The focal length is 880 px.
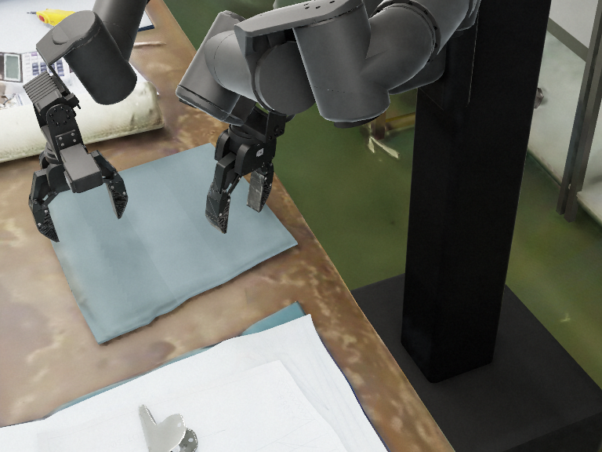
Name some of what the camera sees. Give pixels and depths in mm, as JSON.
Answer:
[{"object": "silver metal clip", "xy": [168, 435], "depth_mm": 1112}]

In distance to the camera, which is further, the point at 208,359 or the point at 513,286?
the point at 513,286

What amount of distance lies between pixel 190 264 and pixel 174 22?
88.2cm

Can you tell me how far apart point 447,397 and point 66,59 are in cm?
109.3

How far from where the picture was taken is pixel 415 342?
1.934 meters

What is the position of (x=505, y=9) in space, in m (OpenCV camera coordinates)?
(0.324, -0.343, 1.394)

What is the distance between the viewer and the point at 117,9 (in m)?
1.314

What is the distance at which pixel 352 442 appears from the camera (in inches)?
44.43

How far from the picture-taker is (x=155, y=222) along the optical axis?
1.494m

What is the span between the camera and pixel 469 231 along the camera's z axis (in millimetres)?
1672

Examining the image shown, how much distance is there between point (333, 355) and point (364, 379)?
0.205 ft

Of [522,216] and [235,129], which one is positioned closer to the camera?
[235,129]

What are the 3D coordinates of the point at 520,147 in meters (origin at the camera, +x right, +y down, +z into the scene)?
(0.396, -0.141, 1.593)

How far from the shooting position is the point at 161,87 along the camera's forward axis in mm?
1856

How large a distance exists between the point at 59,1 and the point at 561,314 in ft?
5.095

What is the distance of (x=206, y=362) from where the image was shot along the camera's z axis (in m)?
1.233

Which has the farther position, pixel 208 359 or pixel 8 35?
pixel 8 35

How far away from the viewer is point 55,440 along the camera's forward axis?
3.733 feet
